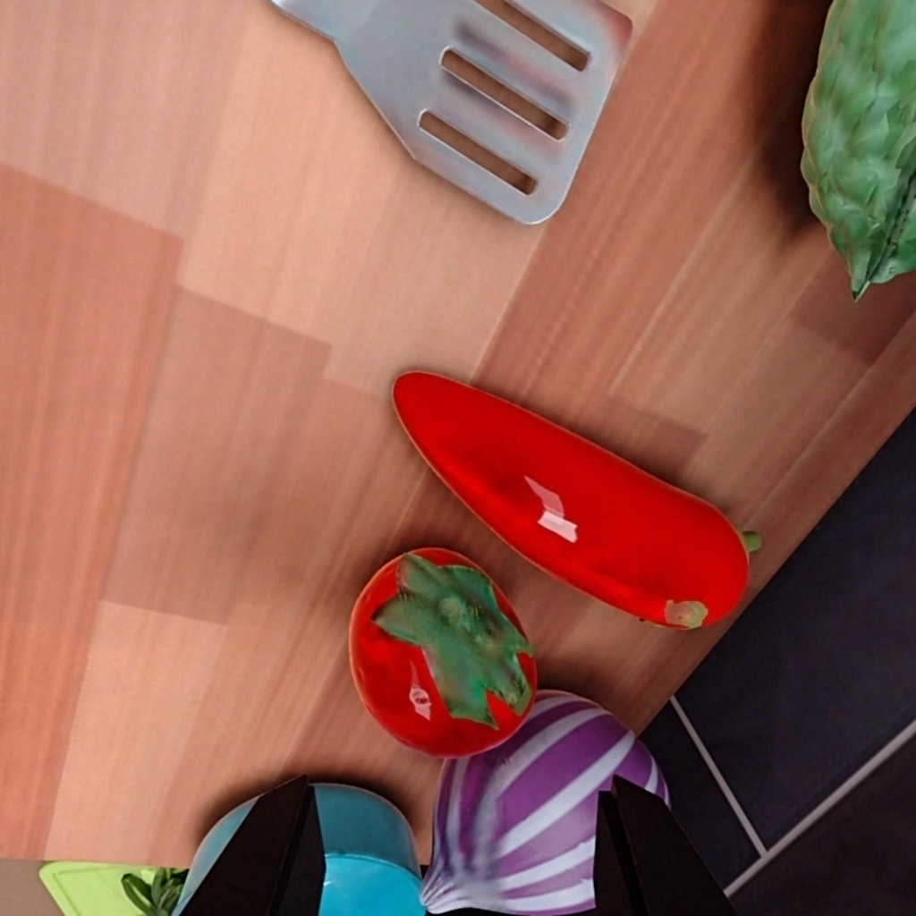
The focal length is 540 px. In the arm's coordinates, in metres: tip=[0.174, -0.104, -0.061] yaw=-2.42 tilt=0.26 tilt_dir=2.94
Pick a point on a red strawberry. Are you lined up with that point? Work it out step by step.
Red strawberry: at (432, 613)
Spot straight below the gripper: (442, 750)
Gap right in the picture ≈ -0.001 m
Gap up in the picture ≈ 0.023 m
Picture right, in the arm's axes = (cos(yaw), sin(yaw)) = (cos(-2.42), sin(-2.42)) = (-0.751, -0.661)
Picture up, in the arm's axes = (-sin(yaw), cos(yaw)) = (0.661, -0.751)
Move = gap right × picture right + gap up × picture up = -0.001 × (-0.751, -0.661) + 0.023 × (0.661, -0.751) = (0.016, -0.017) m
Target = tip + move = (0.174, -0.104) + (0.016, -0.017) = (0.190, -0.121) m
Distance to move = √(0.016² + (-0.017)²) = 0.023 m
Lined up (within 0.02 m)? 0.023 ≥ 0.02, so no
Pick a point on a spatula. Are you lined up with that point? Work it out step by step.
Spatula: at (366, 42)
Spot straight below the gripper: (442, 750)
Gap right in the picture ≈ -0.005 m
Gap up in the picture ≈ 0.117 m
Picture right, in the arm's axes = (cos(yaw), sin(yaw)) = (cos(-2.42), sin(-2.42)) = (-0.751, -0.661)
Picture up, in the arm's axes = (-sin(yaw), cos(yaw)) = (0.661, -0.751)
Move = gap right × picture right + gap up × picture up = -0.005 × (-0.751, -0.661) + 0.117 × (0.661, -0.751) = (0.081, -0.085) m
Target = tip + move = (0.174, -0.104) + (0.081, -0.085) = (0.255, -0.189) m
Distance to move = √(0.081² + (-0.085)²) = 0.117 m
Lined up (within 0.02 m)? 0.117 ≥ 0.02, so no
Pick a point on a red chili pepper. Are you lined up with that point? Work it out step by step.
Red chili pepper: at (633, 521)
Spot straight below the gripper: (442, 750)
Gap right in the picture ≈ 0.040 m
Gap up in the picture ≈ 0.039 m
Picture right, in the arm's axes = (cos(yaw), sin(yaw)) = (cos(-2.42), sin(-2.42)) = (-0.751, -0.661)
Picture up, in the arm's axes = (-sin(yaw), cos(yaw)) = (0.661, -0.751)
Move = gap right × picture right + gap up × picture up = 0.040 × (-0.751, -0.661) + 0.039 × (0.661, -0.751) = (-0.004, -0.056) m
Target = tip + move = (0.174, -0.104) + (-0.004, -0.056) = (0.170, -0.160) m
Distance to move = √((-0.004)² + (-0.056)²) = 0.056 m
Lined up (within 0.02 m)? 0.056 ≥ 0.02, so no
